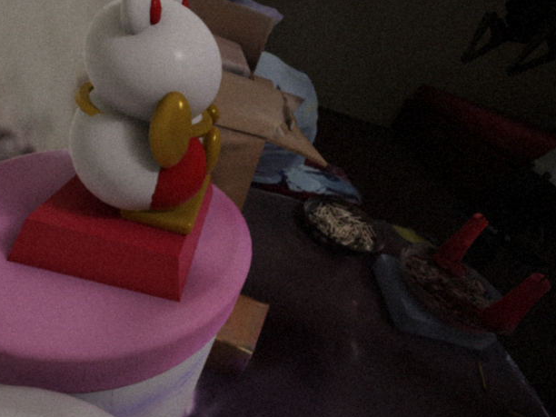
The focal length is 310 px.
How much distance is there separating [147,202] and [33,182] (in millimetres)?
73

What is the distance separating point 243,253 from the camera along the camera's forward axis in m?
0.143

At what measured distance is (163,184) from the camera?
0.317 feet

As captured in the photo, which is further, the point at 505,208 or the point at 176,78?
the point at 505,208

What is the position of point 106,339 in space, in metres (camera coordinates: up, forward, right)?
(-0.041, 0.090, -0.053)

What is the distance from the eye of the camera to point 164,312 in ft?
0.337

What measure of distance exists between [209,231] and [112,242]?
0.052 meters

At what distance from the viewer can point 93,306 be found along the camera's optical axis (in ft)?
0.310

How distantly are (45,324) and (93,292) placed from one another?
16 mm

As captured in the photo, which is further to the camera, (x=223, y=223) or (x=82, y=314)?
(x=223, y=223)

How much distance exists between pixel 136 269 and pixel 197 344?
0.133 feet

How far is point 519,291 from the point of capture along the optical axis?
0.366m

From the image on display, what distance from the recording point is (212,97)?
3.89 inches

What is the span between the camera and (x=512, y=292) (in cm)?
37.3

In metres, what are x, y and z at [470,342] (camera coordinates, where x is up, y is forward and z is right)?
(-0.168, 0.406, 0.237)

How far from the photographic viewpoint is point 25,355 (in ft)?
0.266

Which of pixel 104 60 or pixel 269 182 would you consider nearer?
pixel 104 60
